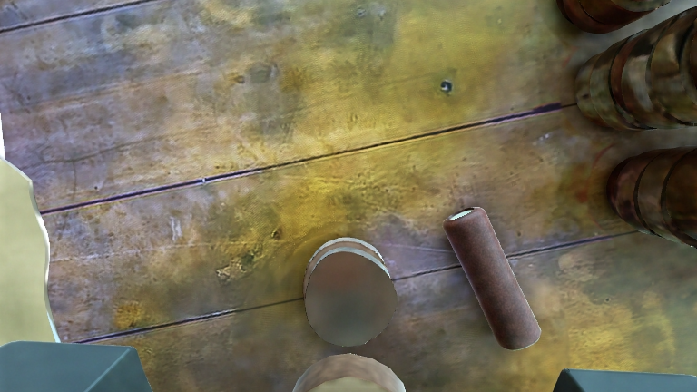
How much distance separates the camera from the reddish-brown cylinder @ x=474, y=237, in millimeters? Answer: 247 millimeters
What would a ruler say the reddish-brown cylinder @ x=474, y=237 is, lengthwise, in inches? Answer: 4.3 inches
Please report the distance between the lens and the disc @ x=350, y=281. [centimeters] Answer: 23.9 centimeters
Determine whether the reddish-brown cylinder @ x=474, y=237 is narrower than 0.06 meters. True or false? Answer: true
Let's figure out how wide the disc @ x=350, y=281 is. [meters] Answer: 0.063 meters
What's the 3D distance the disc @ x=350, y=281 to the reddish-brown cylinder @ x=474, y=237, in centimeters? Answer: 9.2 centimeters
